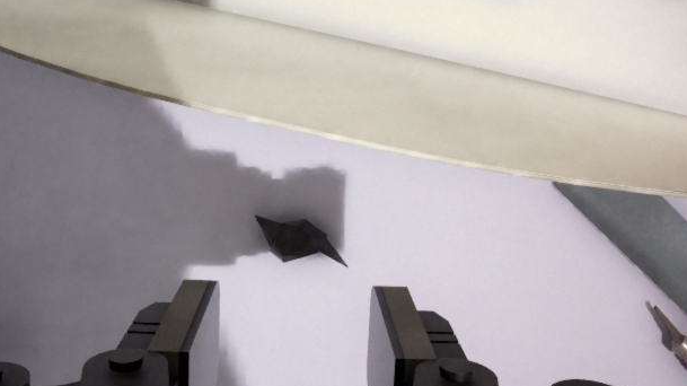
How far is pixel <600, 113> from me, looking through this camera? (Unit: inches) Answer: 8.5 inches, roughly.
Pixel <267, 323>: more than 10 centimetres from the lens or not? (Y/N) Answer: Y
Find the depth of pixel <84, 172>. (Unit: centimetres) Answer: Roughly 23.8 centimetres from the viewpoint.
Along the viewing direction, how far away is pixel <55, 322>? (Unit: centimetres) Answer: Maybe 24.9 centimetres.
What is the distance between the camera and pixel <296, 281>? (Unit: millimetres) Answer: 249 millimetres.
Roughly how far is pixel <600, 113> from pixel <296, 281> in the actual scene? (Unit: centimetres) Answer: My estimate is 10.3 centimetres.
